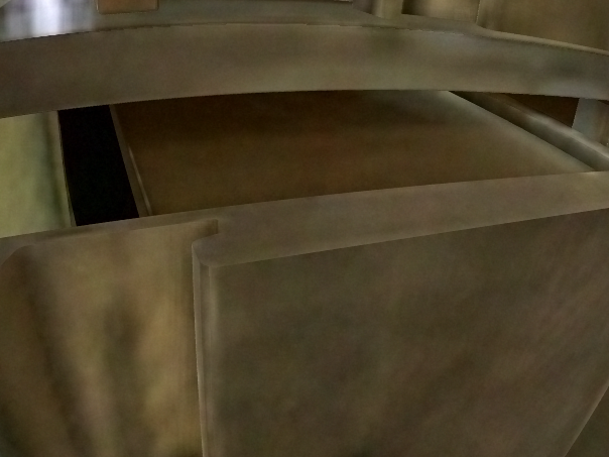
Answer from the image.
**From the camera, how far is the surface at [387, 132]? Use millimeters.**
162mm

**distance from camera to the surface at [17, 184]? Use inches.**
8.6in

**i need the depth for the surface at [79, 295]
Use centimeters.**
8.4cm

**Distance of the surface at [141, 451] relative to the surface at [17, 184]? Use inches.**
6.3in

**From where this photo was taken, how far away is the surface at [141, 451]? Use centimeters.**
10.9cm

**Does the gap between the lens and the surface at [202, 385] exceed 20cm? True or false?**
false

